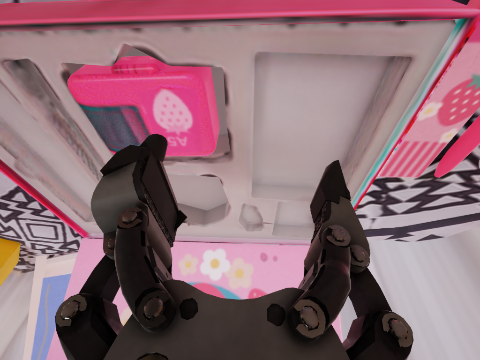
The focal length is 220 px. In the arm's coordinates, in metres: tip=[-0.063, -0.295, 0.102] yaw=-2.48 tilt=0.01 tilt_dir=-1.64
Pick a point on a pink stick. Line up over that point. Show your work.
Pink stick: pixel (473, 131)
Going straight down, the gripper lands at: (248, 133)
Gap right in the image ≈ 0.200 m
Gap up in the image ≈ -0.025 m
Image right, in the arm's axes = (cos(yaw), sin(yaw)) = (cos(-2.48), sin(-2.48)) = (-0.789, -0.614)
Image up, in the arm's axes = (-sin(yaw), cos(yaw)) = (0.614, -0.789)
Move = gap right * image right + gap up * image up = 0.200 * (-0.789, -0.614) + (-0.025) * (0.614, -0.789) = (-0.173, -0.103) m
Goal = tip + move = (-0.063, -0.295) + (-0.173, -0.103) = (-0.236, -0.398) m
Length of the move = sqrt((-0.173)^2 + (-0.103)^2) = 0.201 m
Lined up before moving (within 0.02 m)? 0.201 >= 0.02, so no
